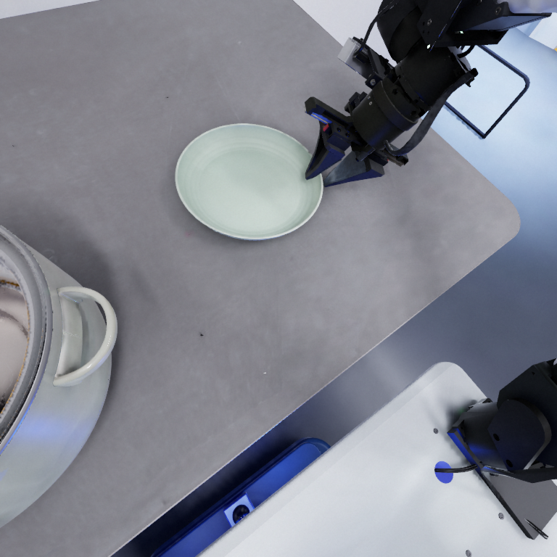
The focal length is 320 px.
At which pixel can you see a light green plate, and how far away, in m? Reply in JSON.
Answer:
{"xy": [230, 189], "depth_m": 0.439}

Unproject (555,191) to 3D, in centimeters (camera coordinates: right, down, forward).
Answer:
(143.0, -44.7, 164.3)

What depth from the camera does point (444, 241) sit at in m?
0.455

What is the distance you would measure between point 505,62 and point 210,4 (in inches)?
61.17

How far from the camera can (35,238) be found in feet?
1.239

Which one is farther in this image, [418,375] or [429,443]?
[418,375]

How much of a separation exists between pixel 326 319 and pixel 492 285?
4.216 ft

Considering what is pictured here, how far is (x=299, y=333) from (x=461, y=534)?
241mm

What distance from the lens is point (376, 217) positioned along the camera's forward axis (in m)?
0.458

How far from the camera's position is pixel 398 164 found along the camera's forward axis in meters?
0.423

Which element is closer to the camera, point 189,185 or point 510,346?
point 189,185

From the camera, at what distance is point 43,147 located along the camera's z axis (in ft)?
1.420

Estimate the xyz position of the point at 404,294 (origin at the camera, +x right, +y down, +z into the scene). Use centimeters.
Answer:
(16.2, 2.1, 41.1)

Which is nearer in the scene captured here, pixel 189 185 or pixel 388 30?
pixel 388 30

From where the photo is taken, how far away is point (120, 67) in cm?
51.7

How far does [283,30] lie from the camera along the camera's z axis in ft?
2.029

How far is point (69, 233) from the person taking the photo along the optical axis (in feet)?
1.265

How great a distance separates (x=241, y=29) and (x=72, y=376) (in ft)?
2.187
